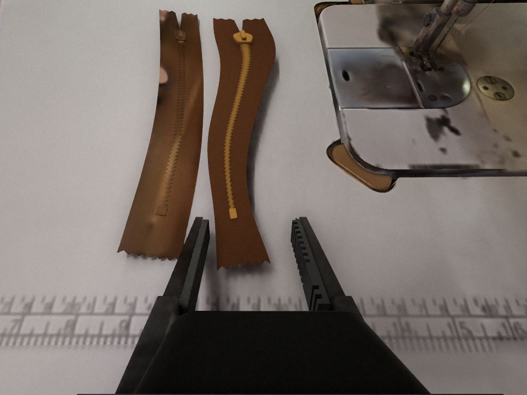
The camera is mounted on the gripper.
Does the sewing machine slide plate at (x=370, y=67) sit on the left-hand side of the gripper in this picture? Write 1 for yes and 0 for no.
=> 0
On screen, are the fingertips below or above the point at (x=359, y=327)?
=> above
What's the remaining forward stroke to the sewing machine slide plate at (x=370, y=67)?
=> 11.0cm
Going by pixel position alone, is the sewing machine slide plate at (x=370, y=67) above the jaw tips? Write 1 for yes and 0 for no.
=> 1
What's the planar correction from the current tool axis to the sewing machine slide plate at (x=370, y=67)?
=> 9.2cm right / 7.3cm up
